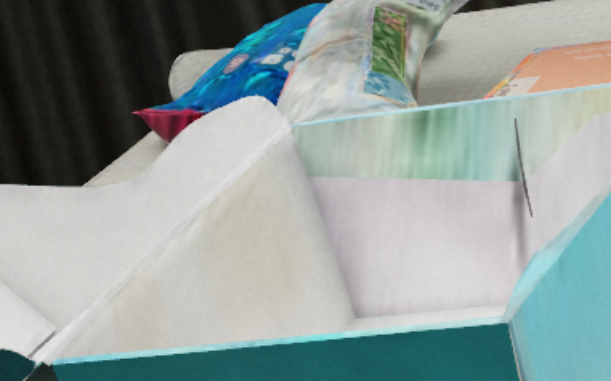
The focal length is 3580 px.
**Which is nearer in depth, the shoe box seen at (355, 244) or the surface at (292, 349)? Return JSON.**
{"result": "surface at (292, 349)"}

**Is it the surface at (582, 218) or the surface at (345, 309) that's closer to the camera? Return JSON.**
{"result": "surface at (582, 218)"}

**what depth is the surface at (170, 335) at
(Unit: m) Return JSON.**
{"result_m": 1.51}

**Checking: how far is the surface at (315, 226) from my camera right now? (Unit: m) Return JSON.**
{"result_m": 1.65}

